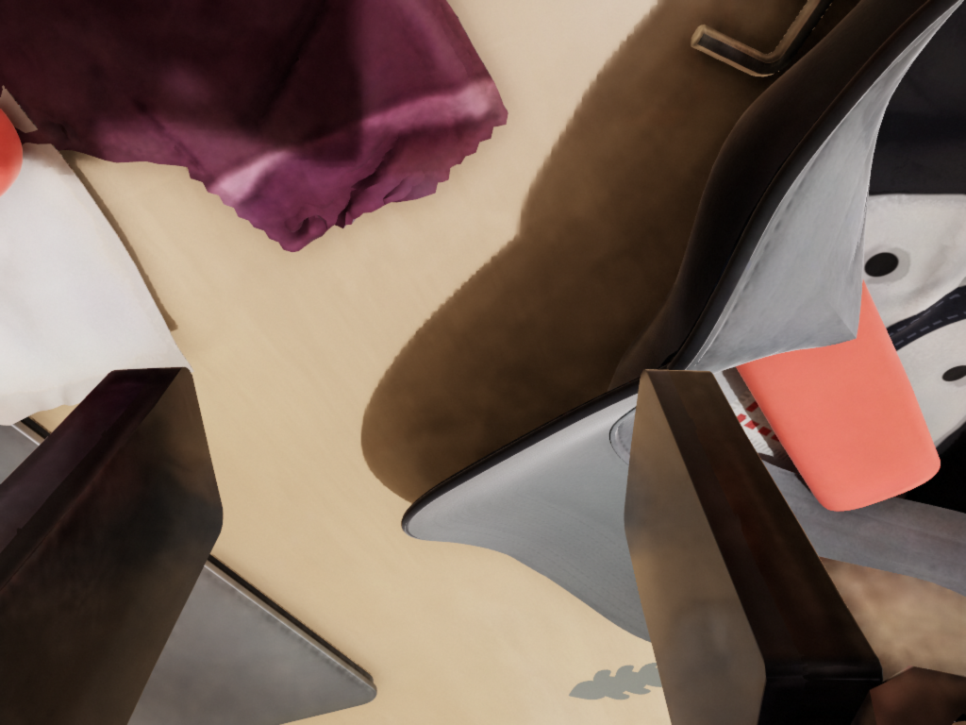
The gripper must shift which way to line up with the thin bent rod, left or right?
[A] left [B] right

[B] right

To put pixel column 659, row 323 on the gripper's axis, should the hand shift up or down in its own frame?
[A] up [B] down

[B] down

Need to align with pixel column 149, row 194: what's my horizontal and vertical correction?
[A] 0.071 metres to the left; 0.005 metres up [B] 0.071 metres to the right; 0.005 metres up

[A] 0.071 metres to the left; 0.005 metres up

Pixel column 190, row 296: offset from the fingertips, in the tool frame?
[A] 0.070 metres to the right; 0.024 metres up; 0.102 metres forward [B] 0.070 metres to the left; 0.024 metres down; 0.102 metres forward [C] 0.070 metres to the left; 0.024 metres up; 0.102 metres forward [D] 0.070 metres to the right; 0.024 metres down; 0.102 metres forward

[B] 0.070 metres to the left; 0.024 metres down; 0.102 metres forward

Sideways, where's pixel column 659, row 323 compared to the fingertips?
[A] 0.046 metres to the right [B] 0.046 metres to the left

[A] 0.046 metres to the right

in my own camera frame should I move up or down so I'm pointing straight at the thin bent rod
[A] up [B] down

[A] up

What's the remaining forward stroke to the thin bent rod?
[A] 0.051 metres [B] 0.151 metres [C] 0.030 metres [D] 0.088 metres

[D] 0.088 metres

